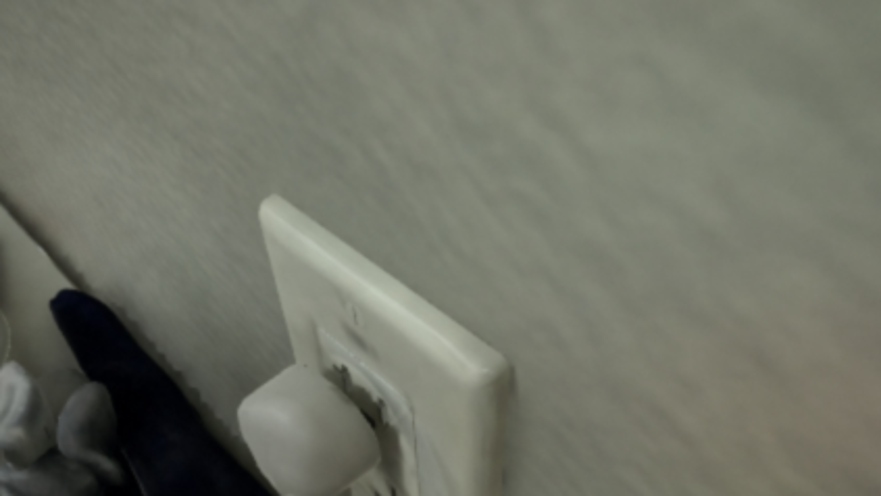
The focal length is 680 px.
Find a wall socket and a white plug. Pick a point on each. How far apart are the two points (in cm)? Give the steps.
Wall socket: pixel (452, 424), depth ≈ 13.4 cm
White plug: pixel (307, 407), depth ≈ 14.1 cm
Gap in the image plane ≈ 3.0 cm
Depth gap = 14.1 − 13.4 = 0.7 cm
Distance = √(gap in the image plane² + depth gap²) = √(3.0² + 0.7²) = 3.1 cm
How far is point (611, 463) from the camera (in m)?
0.12
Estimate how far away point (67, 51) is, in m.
0.22
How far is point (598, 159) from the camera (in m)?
0.08
